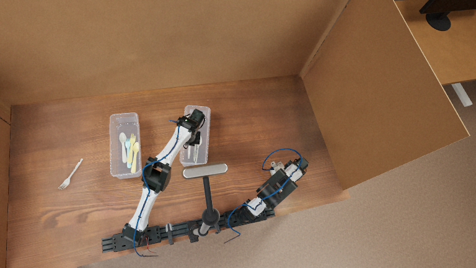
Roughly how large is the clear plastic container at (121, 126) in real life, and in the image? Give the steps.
Physical size ≈ 32.4 cm
Opposite edges: (123, 112), (126, 178)
Size in the image = √((126 - 123)² + (178 - 112)²) = 66 px
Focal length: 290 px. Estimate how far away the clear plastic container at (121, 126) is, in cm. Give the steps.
Distance = focal length × physical size / size in the image = 290 × 32.4 / 66 = 142.4 cm
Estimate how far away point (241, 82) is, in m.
1.715
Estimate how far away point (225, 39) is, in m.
1.358
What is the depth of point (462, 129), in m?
0.863
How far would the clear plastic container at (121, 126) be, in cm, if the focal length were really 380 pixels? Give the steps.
Distance = focal length × physical size / size in the image = 380 × 32.4 / 66 = 186.5 cm
